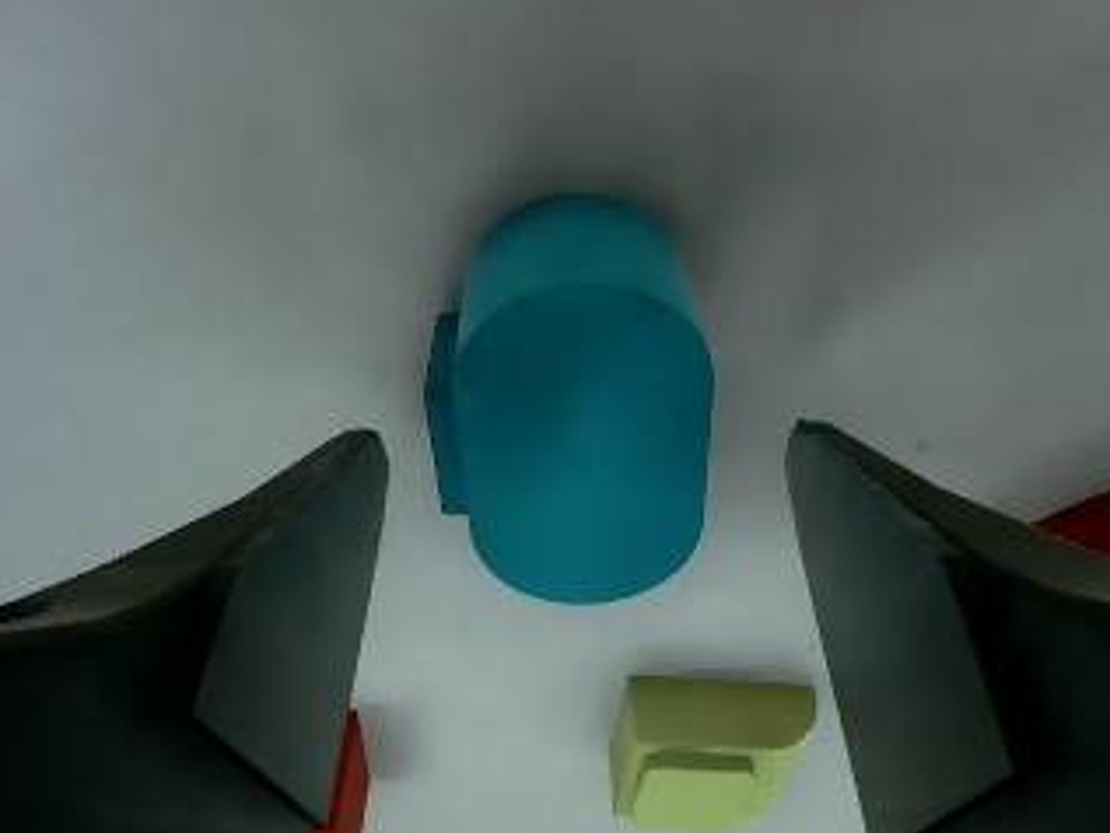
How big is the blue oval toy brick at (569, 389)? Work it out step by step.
Actual span ≈ 7.0 cm
Edge pixels: (569, 192), (569, 604)
Span in the image = 604 - 192 = 412 px
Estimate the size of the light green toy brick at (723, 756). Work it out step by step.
Actual span ≈ 4.5 cm
Edge pixels: (609, 750), (794, 760)
Span in the image = √((794 - 609)² + (760 - 750)²) = 185 px
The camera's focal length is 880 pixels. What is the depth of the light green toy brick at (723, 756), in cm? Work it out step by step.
Distance from the camera = focal length · actual span / span in the image = 880 · 4.5 / 185 = 21.4 cm
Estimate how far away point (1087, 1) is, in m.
0.13
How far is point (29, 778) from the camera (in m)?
0.06
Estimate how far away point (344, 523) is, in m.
0.13
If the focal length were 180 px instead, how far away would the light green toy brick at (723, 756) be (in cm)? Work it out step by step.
Distance from the camera = focal length · actual span / span in the image = 180 · 4.5 / 185 = 4.4 cm
